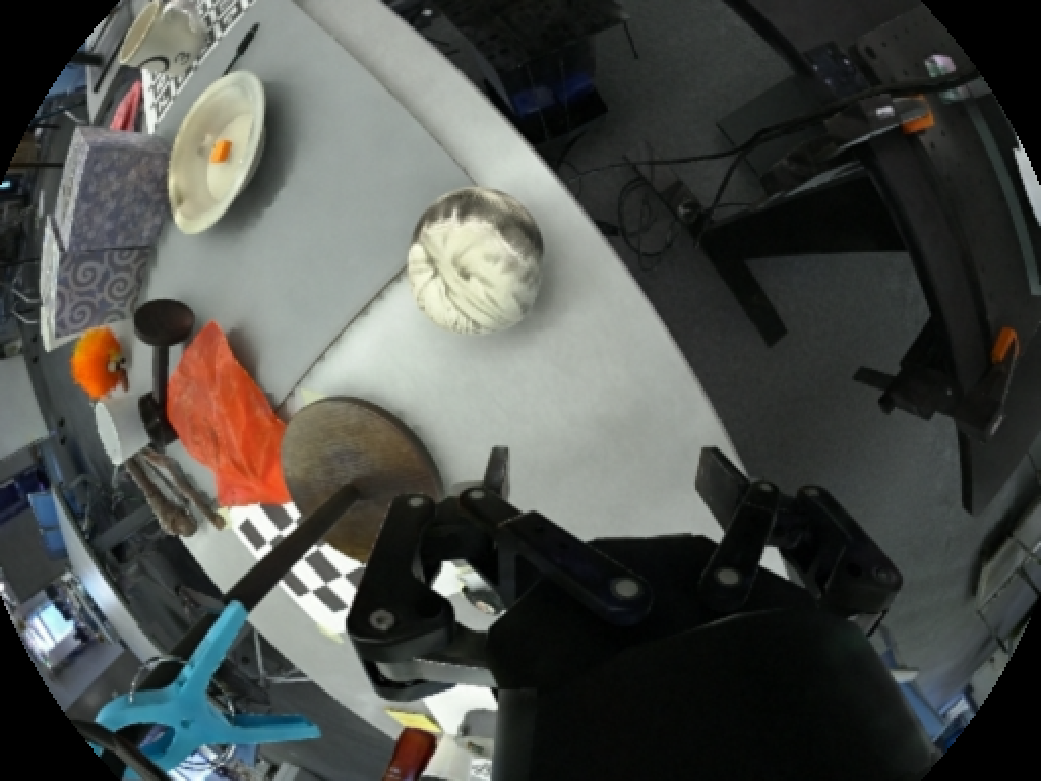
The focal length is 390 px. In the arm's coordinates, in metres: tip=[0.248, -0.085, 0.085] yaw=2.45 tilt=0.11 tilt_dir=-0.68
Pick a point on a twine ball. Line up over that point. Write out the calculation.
Twine ball: pixel (476, 263)
Going straight down, the gripper lands at: (596, 394)
Offset right in the picture ~ -0.067 m
Offset up in the picture ~ 0.085 m
Picture right, in the arm's axes = (cos(yaw), sin(yaw)) = (cos(2.45), sin(2.45)) = (-0.770, 0.638)
Picture up, in the arm's axes = (-sin(yaw), cos(yaw)) = (-0.638, -0.770)
Move = offset right * picture right + offset up * picture up = -0.067 * (-0.770, 0.638) + 0.085 * (-0.638, -0.770) = (-0.003, -0.108) m
Goal = tip + move = (0.248, -0.085) + (-0.003, -0.108) = (0.245, -0.193) m
Length of the move = sqrt((-0.003)**2 + (-0.108)**2) = 0.108 m
Lined up before the move (within 0.02 m)? 0.108 >= 0.02, so no
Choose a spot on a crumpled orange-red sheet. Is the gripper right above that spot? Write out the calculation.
Crumpled orange-red sheet: pixel (202, 387)
Going straight down, the gripper lands at: (596, 394)
Offset right in the picture ~ -0.365 m
Offset up in the picture ~ -0.006 m
Picture right, in the arm's axes = (cos(yaw), sin(yaw)) = (cos(2.45), sin(2.45)) = (-0.770, 0.638)
Picture up, in the arm's axes = (-sin(yaw), cos(yaw)) = (-0.638, -0.770)
Move = offset right * picture right + offset up * picture up = -0.365 * (-0.770, 0.638) + (-0.006) * (-0.638, -0.770) = (0.285, -0.228) m
Goal = tip + move = (0.248, -0.085) + (0.285, -0.228) = (0.533, -0.313) m
Length of the move = sqrt(0.285**2 + (-0.228)**2) = 0.365 m
Lined up (within 0.02 m)? 0.365 >= 0.02, so no
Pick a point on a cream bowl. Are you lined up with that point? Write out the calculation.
Cream bowl: pixel (216, 186)
Going straight down, the gripper lands at: (596, 394)
Offset right in the picture ~ -0.357 m
Offset up in the picture ~ 0.193 m
Picture right, in the arm's axes = (cos(yaw), sin(yaw)) = (cos(2.45), sin(2.45)) = (-0.770, 0.638)
Picture up, in the arm's axes = (-sin(yaw), cos(yaw)) = (-0.638, -0.770)
Move = offset right * picture right + offset up * picture up = -0.357 * (-0.770, 0.638) + 0.193 * (-0.638, -0.770) = (0.152, -0.376) m
Goal = tip + move = (0.248, -0.085) + (0.152, -0.376) = (0.400, -0.461) m
Length of the move = sqrt(0.152**2 + (-0.376)**2) = 0.406 m
Lined up (within 0.02 m)? 0.406 >= 0.02, so no
